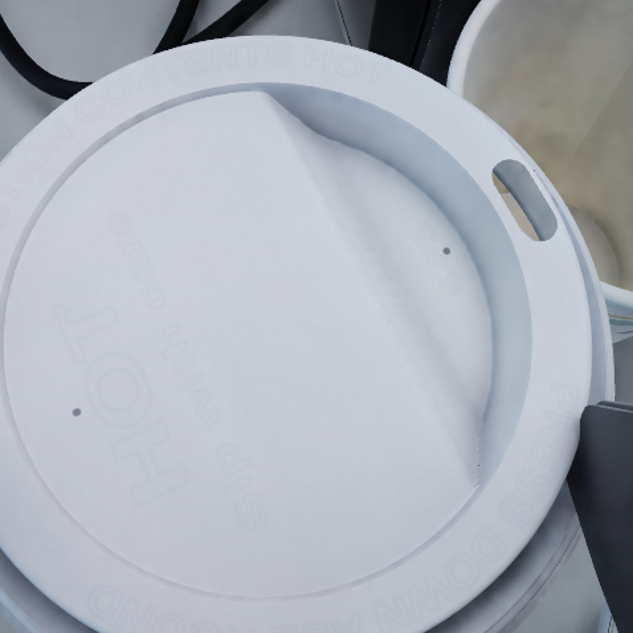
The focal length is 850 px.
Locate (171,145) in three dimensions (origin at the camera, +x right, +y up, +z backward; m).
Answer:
(-0.018, 0.021, -0.103)

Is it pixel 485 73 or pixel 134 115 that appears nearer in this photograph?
pixel 134 115

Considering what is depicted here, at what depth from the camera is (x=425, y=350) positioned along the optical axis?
103 millimetres

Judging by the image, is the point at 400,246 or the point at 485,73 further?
the point at 485,73

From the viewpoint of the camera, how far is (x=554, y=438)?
0.309ft

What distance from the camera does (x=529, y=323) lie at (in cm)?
9.8

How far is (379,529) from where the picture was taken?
0.092m

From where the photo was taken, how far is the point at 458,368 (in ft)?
0.341

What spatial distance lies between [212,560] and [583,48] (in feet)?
0.579

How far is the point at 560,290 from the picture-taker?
9.9cm

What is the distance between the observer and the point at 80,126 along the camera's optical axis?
0.102 meters

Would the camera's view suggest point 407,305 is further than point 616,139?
No

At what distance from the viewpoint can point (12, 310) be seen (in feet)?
0.318

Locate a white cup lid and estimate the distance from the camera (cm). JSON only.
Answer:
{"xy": [315, 360], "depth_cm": 9.7}

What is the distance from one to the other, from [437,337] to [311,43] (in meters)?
0.040

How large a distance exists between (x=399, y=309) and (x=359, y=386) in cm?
1.2

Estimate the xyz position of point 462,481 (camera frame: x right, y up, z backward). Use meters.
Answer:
(0.016, -0.018, -0.094)
